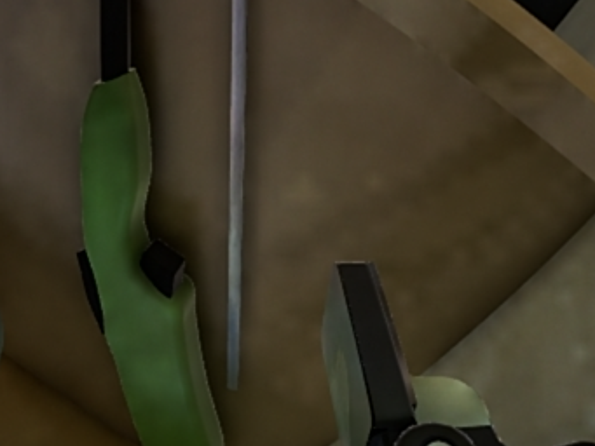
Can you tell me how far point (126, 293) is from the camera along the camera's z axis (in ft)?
0.736

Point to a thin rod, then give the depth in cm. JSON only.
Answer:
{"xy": [236, 263], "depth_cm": 22.8}

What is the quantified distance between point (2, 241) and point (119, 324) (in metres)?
0.071

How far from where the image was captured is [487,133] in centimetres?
18.9

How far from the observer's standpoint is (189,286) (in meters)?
0.234

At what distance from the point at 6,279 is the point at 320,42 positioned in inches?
7.13

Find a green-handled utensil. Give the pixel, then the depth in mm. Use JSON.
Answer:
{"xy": [114, 138], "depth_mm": 195}

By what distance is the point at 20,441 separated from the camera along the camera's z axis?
267 millimetres

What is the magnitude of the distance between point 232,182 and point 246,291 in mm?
49

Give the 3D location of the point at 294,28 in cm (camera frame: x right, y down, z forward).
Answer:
(0.0, -5.9, 18.4)

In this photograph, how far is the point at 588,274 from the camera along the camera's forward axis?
0.179 meters

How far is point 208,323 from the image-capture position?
0.821 feet

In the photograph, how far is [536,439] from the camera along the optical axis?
0.156m

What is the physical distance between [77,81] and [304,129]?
8.2cm

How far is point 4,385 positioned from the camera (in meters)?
0.281

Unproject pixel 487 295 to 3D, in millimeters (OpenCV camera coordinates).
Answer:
(68, 26, 218)
